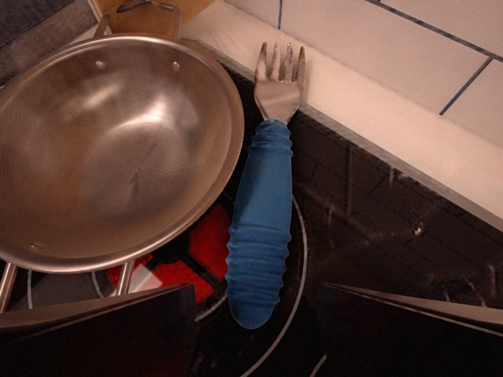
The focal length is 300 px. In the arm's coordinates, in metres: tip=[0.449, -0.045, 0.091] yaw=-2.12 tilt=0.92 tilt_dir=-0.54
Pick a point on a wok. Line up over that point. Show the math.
Wok: at (152, 118)
Going straight down, the gripper lands at: (256, 296)
Error right in the picture ≈ -0.048 m
Error up in the picture ≈ 0.081 m
Picture right, in the arm's axes = (cos(yaw), sin(yaw)) = (cos(-2.12), sin(-2.12)) = (-0.522, -0.853)
Picture up, in the arm's axes = (-sin(yaw), cos(yaw)) = (0.853, -0.522)
Move = error right · picture right + error up · picture up = -0.048 · (-0.522, -0.853) + 0.081 · (0.853, -0.522) = (0.094, -0.001) m
Goal = tip + move = (0.449, -0.045) + (0.094, -0.001) = (0.543, -0.046) m
Length of the move = √(0.094² + (-0.001)²) = 0.094 m
Lined up before the move (within 0.02 m)? 0.094 ≥ 0.02, so no
